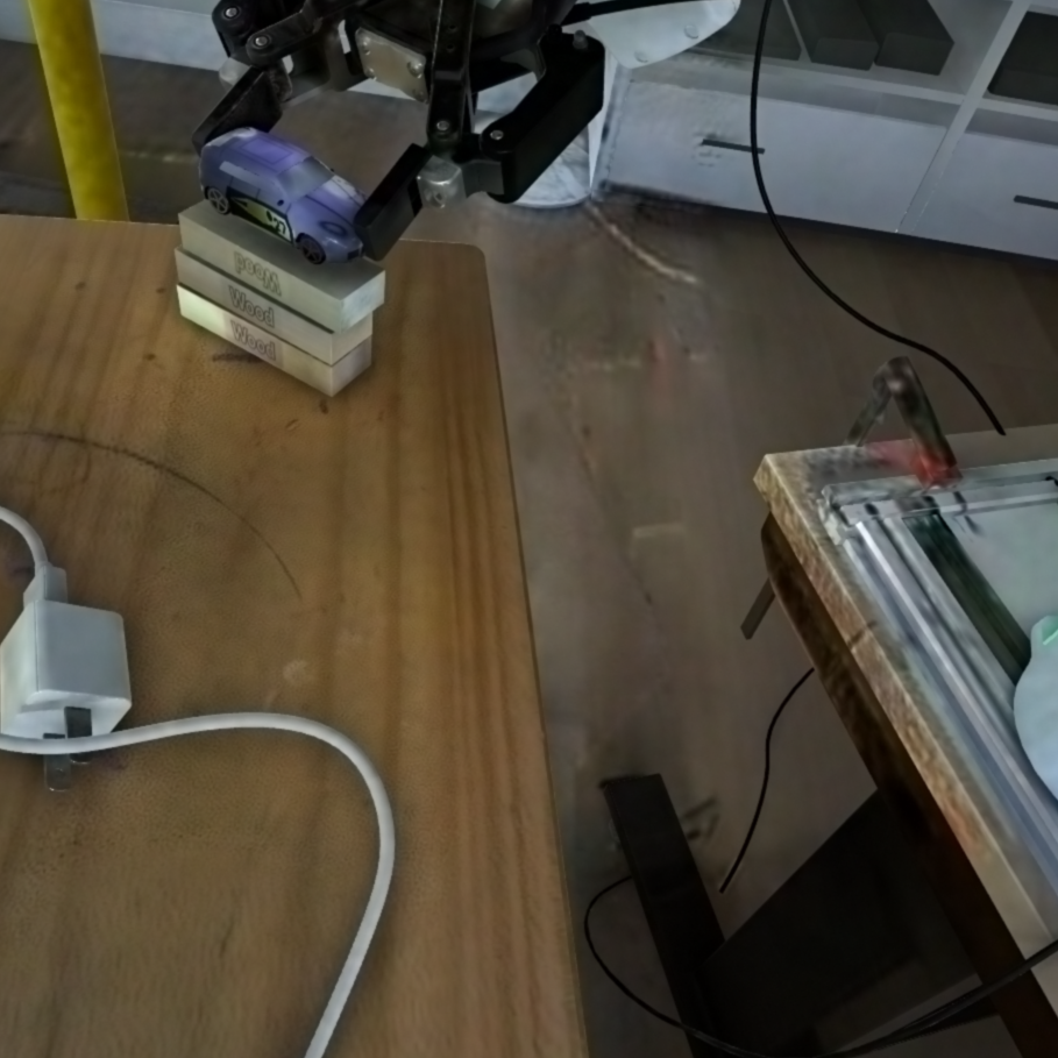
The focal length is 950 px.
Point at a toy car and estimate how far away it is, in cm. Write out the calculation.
Position in the image: (265, 164)
Opposite edges: (202, 149), (353, 231)
Span in pixels = √((353 - 202)² + (231 - 149)²) = 172 px
Real span ≈ 6.1 cm
Distance from the camera = focal length · real span / span in pixels = 950 · 6.1 / 172 = 33.7 cm
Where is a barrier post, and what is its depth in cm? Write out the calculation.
Position in the image: (77, 130)
Opposite edges: (51, 102), (107, 92)
Span in pixels = √((107 - 51)² + (102 - 92)²) = 57 px
Real span ≈ 6.3 cm
Distance from the camera = focal length · real span / span in pixels = 950 · 6.3 / 57 = 105.0 cm
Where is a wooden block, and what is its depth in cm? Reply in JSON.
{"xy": [264, 349], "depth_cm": 36.3}
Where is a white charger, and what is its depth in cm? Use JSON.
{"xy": [82, 681], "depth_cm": 23.9}
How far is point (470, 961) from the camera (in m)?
0.236
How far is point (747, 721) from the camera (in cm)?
138.9
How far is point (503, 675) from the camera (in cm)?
29.1
